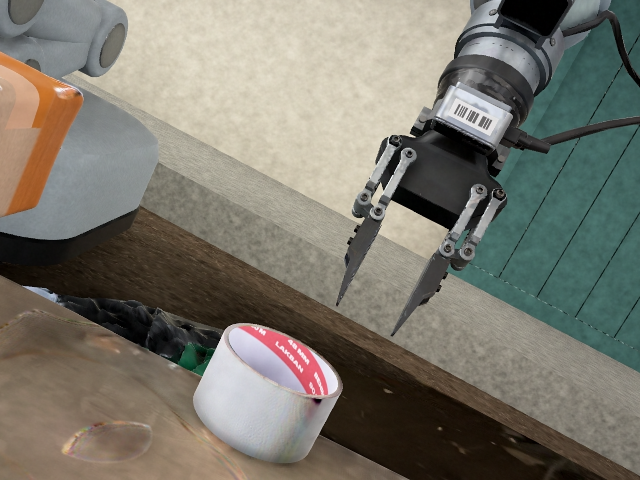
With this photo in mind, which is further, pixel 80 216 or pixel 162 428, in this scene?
pixel 80 216

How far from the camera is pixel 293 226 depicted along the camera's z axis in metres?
1.89

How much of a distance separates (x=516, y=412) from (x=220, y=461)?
151.3 cm

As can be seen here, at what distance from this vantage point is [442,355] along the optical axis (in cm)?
179.2

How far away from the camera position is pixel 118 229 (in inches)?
54.27

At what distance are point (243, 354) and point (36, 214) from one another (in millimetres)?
710

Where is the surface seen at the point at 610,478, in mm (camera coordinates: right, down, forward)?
(672, 552, 1632)

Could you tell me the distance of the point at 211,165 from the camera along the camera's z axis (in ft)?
7.06

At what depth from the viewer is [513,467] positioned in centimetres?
140.0

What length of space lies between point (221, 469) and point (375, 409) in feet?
3.29

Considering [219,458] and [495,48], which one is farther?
[495,48]

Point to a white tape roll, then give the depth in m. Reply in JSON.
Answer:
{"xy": [285, 400], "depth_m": 0.389}

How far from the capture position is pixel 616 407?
1739mm

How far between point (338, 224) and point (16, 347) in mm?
1868

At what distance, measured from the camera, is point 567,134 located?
433mm

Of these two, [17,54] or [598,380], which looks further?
[598,380]

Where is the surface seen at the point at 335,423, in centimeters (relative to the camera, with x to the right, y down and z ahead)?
(2.6, 31.3, 118.7)

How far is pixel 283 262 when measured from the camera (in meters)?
1.83
